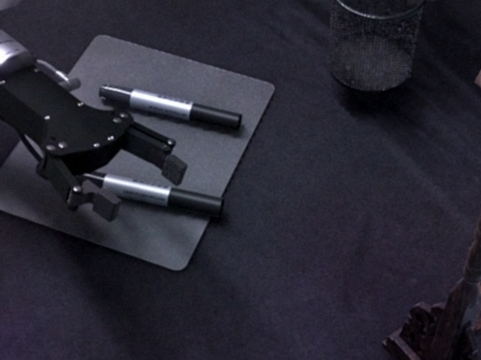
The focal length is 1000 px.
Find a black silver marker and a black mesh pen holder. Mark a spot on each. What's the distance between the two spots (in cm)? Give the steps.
Black silver marker: at (190, 113), depth ≈ 92.2 cm
Black mesh pen holder: at (370, 71), depth ≈ 90.5 cm
Gap in the image plane ≈ 16.9 cm
Depth gap = 92.2 - 90.5 = 1.7 cm
Total distance = √(gap in the image plane² + depth gap²) = √(16.9² + 1.7²) = 17.0 cm
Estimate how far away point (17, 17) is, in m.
1.024
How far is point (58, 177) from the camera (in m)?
0.712
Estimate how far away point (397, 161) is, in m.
0.919
